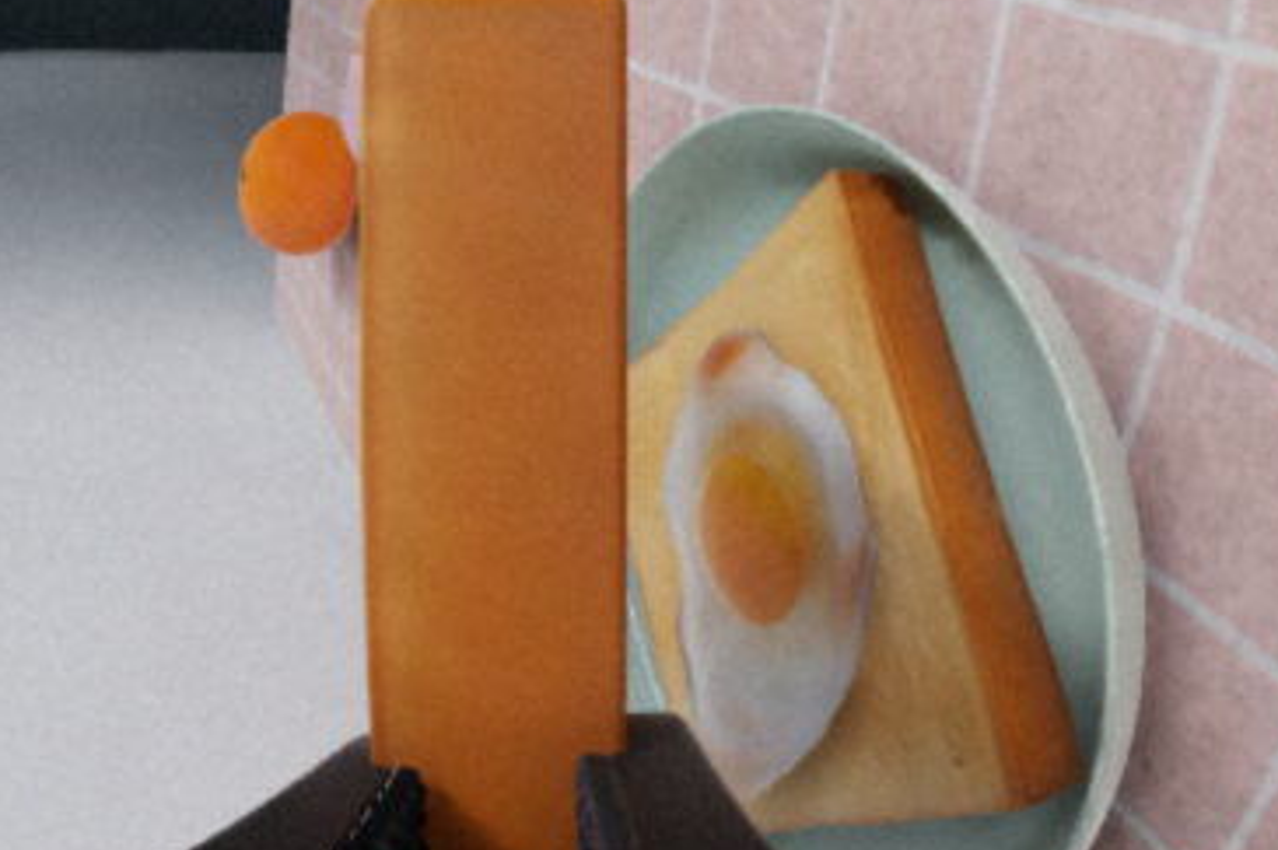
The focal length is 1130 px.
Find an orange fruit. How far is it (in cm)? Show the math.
Pixel: (288, 215)
Endpoints: (297, 111), (297, 255)
Size in pixels = 255 - 111 = 144 px
Real size: about 7.2 cm
Distance from the camera = focal length * real size / size in pixels = 1130 * 7.2 / 144 = 56.5 cm
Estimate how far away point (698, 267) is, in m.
0.266
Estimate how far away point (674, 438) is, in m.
0.244
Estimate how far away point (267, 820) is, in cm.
5.4
